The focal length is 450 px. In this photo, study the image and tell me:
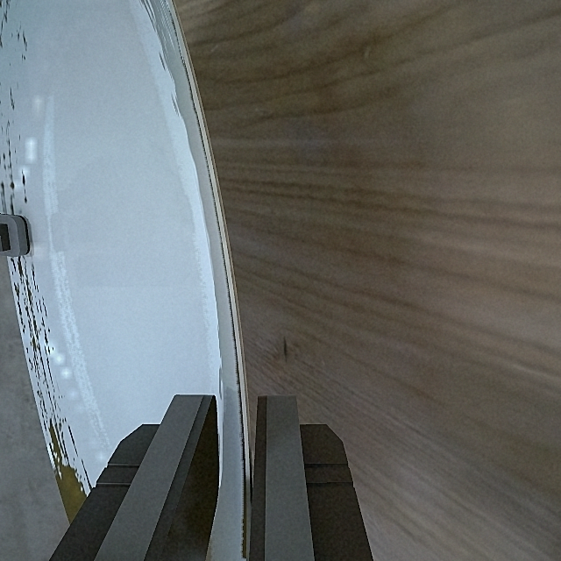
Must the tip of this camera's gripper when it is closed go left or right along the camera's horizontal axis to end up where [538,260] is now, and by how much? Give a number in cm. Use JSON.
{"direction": "right", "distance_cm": 7.3}

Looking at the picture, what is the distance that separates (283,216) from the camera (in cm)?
20.3

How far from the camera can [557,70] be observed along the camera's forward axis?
4.12 inches

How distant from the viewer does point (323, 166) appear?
176 mm

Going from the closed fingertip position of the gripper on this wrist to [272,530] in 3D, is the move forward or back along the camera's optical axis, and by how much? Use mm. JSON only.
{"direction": "back", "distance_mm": 28}

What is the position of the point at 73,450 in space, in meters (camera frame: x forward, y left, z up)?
(0.232, 0.106, -0.087)

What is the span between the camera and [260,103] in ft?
0.667

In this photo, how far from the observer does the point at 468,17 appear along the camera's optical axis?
120 mm

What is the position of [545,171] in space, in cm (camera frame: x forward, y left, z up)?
(11.0, -6.4, 2.6)

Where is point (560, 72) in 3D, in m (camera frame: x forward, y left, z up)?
(0.104, -0.064, 0.048)

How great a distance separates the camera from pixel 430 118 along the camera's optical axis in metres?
0.134

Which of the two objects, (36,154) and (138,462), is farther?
(36,154)

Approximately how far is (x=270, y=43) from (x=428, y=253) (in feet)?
0.377

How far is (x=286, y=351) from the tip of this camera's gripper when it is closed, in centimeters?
14.3

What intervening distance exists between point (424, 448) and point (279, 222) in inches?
4.34

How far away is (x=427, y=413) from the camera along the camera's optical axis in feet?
0.502

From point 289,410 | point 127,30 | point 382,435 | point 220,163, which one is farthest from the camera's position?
point 220,163

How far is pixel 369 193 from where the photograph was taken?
158mm

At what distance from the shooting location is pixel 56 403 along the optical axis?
0.813 ft

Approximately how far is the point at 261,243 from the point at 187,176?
0.132m

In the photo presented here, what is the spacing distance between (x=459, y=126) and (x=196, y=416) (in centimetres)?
10.6

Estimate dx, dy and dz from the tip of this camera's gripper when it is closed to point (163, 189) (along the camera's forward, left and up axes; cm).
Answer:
(3.0, 2.0, 5.3)

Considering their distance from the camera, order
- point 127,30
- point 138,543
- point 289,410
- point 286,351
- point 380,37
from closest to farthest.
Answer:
point 138,543, point 289,410, point 127,30, point 380,37, point 286,351

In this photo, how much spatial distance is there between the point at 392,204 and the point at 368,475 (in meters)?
0.109

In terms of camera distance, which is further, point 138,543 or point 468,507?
point 468,507

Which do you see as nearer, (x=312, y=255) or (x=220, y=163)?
(x=312, y=255)

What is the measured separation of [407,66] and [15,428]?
928 millimetres
